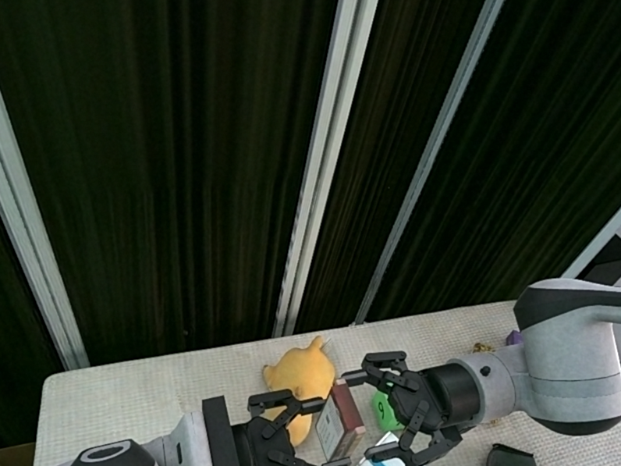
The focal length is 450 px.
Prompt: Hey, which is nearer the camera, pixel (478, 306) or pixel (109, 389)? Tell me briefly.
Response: Pixel (109, 389) is nearer.

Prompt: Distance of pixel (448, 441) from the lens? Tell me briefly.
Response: It's 0.534m away.

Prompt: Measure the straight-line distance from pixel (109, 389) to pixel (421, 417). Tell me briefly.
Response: My estimate is 0.583m.

